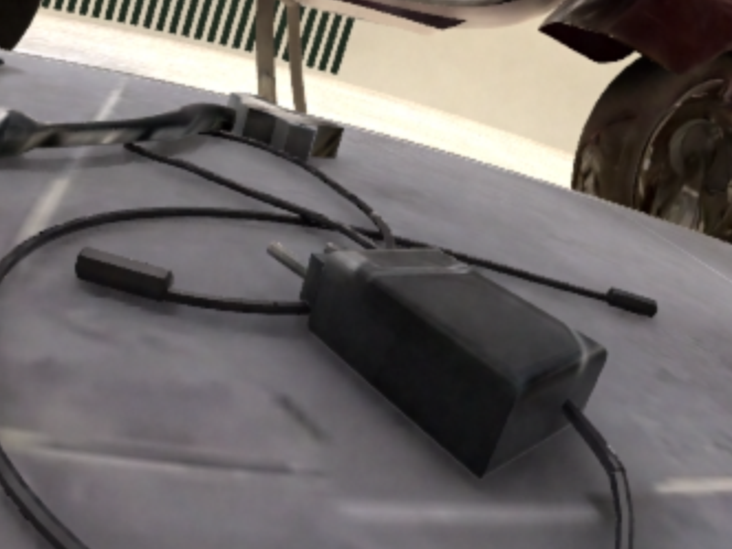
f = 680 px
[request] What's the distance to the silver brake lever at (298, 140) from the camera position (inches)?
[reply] Somewhere near 13.1 inches.
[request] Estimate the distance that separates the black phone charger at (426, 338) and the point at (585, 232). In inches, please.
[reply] Somewhere around 12.2 inches.
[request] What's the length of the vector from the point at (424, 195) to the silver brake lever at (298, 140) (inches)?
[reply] Around 2.9 inches, point to point.
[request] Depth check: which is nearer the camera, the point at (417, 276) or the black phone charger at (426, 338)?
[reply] The black phone charger at (426, 338) is closest.
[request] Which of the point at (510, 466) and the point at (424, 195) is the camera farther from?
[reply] The point at (424, 195) is more distant.
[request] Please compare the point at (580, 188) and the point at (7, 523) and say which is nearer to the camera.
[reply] The point at (7, 523), I think.
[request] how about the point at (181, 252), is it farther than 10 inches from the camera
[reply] no
